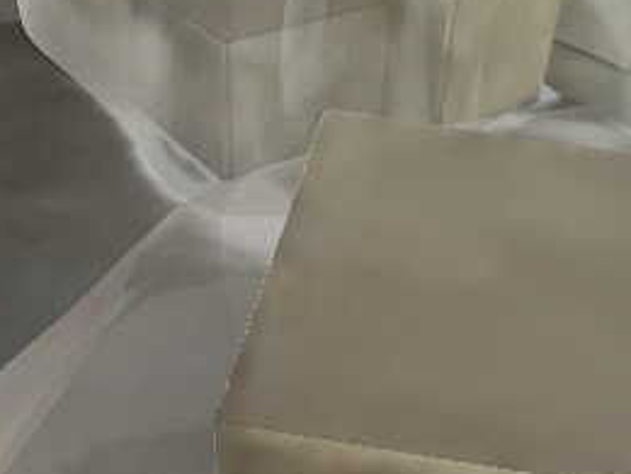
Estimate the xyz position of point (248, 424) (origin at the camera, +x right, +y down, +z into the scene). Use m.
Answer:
(-0.008, 0.023, 0.098)

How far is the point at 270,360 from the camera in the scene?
106 mm

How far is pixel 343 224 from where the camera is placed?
13.0 centimetres

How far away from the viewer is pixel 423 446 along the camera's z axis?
96 mm

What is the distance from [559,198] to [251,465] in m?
0.074

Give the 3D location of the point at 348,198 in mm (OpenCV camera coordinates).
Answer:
(6, -7, 136)

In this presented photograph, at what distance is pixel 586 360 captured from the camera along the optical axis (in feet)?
0.353

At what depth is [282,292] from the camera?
11.6cm

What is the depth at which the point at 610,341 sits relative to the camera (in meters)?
0.111

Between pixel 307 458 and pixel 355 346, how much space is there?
17mm

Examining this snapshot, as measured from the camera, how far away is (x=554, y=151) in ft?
0.499

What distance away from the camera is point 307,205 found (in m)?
0.134
